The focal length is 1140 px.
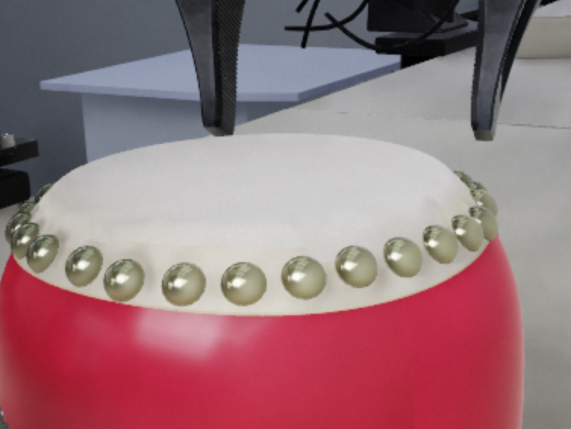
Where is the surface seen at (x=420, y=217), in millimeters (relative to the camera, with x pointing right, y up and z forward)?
(31, -1, 258)

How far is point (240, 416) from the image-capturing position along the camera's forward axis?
0.235 meters

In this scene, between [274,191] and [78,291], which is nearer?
[78,291]

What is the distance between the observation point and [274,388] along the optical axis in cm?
23.5

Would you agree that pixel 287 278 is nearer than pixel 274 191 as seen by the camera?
Yes

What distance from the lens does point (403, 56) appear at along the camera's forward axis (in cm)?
161.1

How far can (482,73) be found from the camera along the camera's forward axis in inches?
16.41

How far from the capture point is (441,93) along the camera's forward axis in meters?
1.040

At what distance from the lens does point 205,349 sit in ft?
0.774

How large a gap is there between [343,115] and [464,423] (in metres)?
0.706

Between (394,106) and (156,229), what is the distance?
0.751m

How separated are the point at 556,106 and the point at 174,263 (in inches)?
29.84

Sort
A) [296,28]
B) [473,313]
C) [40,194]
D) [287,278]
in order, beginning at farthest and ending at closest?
[296,28]
[40,194]
[473,313]
[287,278]

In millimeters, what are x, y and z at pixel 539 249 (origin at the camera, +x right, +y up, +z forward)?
(130, -18, 576)

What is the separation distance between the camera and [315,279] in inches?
9.30

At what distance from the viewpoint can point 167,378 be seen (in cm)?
23.7

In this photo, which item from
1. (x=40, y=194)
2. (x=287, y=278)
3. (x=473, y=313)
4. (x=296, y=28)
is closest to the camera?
(x=287, y=278)

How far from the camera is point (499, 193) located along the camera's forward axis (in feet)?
2.252

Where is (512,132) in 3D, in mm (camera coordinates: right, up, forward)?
(172, 62, 857)

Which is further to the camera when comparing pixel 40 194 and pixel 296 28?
pixel 296 28

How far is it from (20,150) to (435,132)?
0.322 m

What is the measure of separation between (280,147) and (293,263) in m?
0.085

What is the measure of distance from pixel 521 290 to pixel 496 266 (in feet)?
0.829
